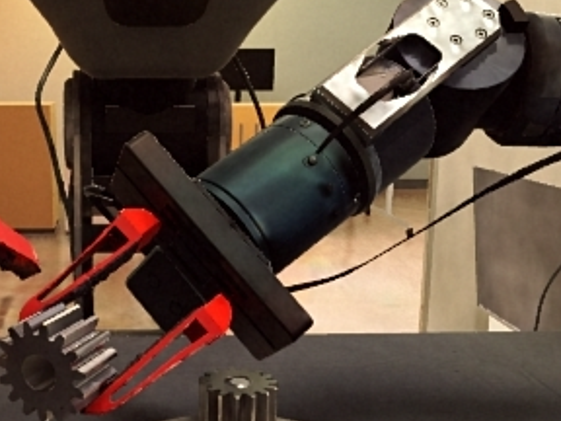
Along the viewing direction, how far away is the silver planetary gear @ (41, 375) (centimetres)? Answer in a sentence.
The silver planetary gear @ (41, 375) sits 29.7 cm from the camera.
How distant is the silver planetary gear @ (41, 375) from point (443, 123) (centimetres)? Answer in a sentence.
The silver planetary gear @ (41, 375) lies at a distance from point (443, 123) of about 22.5 cm.
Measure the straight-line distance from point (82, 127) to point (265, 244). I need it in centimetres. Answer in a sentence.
The real-world distance between point (82, 127) and point (265, 244) is approximately 54.7 cm.
